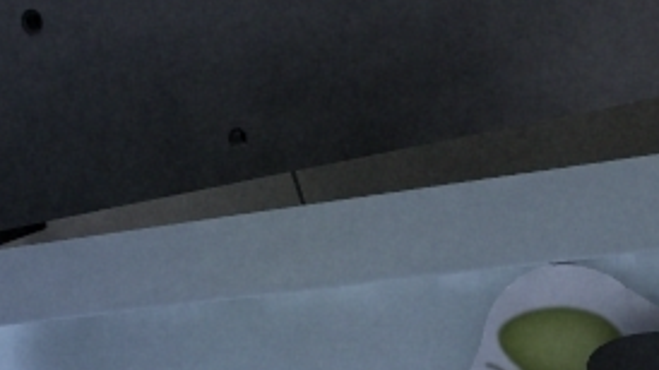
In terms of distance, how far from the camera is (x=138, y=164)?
2.081ft

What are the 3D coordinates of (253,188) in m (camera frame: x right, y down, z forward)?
(-0.061, 0.003, 1.065)

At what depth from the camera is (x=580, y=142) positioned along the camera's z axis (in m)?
0.96

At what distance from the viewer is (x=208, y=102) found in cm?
61.5

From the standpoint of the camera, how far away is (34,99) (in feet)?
2.13

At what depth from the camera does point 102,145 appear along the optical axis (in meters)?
0.64

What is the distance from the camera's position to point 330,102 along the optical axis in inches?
23.34

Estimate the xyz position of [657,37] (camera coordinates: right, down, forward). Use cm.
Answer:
(13.1, -5.9, 53.8)

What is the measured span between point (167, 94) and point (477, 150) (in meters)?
0.42

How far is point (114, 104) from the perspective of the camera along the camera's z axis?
63.3cm

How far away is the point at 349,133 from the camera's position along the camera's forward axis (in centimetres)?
59.2

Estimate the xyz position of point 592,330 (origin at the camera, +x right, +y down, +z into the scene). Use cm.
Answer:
(4.2, 2.3, 21.0)

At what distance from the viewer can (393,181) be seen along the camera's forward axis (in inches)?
40.21
